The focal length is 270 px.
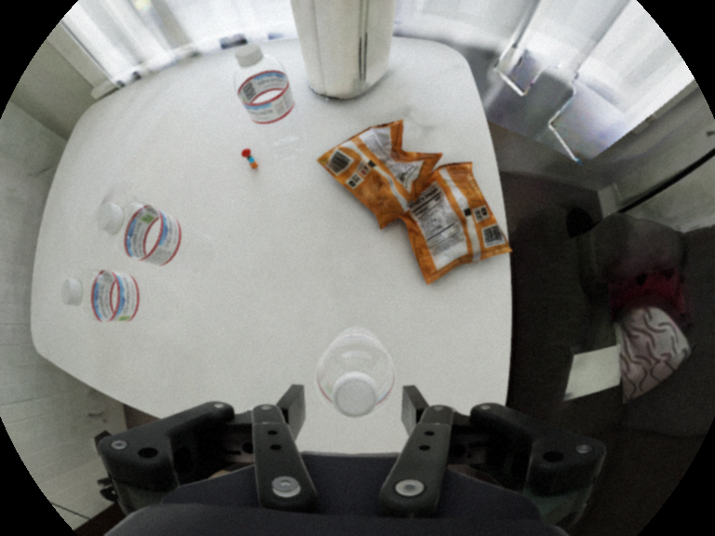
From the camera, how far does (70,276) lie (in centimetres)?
35.7

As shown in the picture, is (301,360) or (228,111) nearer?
(301,360)

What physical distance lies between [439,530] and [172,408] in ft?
1.595

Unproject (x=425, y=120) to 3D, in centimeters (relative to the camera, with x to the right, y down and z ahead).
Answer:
(11.5, -24.9, 39.3)

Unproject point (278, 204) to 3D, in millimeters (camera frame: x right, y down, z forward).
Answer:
(-115, -93, 371)

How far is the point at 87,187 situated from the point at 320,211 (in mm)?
619

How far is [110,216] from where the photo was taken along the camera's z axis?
16.6cm

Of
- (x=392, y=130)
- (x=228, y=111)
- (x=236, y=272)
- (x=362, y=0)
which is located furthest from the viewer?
(x=228, y=111)

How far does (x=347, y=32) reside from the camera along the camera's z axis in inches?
9.91

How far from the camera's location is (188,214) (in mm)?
371

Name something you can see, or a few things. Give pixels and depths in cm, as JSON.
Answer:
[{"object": "water bottle", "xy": [273, 94], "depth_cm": 24.1}, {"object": "orange snack bag", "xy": [370, 155], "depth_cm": 31.1}]

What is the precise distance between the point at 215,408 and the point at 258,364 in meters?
0.279

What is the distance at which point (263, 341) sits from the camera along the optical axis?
0.341 m

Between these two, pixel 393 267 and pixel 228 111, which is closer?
pixel 393 267

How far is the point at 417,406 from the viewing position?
0.103m

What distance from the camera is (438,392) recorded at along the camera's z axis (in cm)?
32.9

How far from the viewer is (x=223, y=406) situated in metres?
0.086

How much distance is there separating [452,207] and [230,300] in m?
0.330
